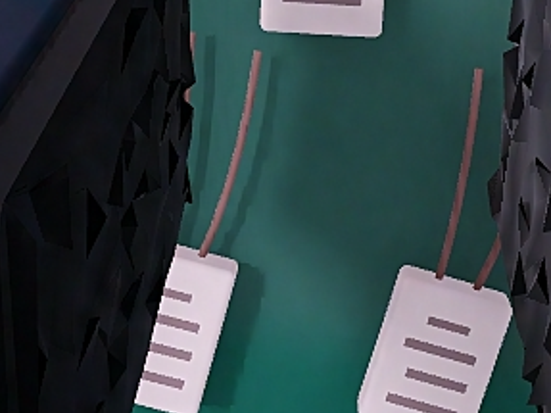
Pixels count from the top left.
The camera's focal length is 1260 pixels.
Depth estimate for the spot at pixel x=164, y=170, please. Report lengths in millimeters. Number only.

82

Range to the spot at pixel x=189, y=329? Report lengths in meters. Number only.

0.116

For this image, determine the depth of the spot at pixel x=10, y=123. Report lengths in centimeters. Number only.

4.9

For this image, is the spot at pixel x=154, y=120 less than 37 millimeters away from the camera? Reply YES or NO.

NO

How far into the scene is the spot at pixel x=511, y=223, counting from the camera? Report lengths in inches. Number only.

3.4

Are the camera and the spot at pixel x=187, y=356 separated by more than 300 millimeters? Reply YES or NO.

NO

